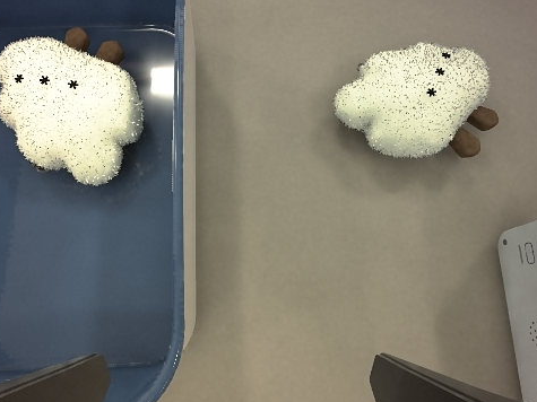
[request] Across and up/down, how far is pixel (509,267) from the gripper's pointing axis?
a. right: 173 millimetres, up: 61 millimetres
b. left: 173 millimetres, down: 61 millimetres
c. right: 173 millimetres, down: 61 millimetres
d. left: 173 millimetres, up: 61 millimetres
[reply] c. right: 173 millimetres, down: 61 millimetres
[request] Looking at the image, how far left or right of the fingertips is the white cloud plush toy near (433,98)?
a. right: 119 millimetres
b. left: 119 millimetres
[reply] a. right: 119 millimetres
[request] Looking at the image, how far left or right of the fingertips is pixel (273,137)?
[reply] Right: 18 millimetres
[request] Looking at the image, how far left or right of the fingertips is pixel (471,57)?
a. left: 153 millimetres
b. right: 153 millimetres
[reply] b. right: 153 millimetres
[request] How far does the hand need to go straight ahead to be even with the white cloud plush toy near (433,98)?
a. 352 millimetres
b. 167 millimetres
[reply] b. 167 millimetres
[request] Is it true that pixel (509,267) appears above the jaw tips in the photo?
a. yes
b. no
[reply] a. yes
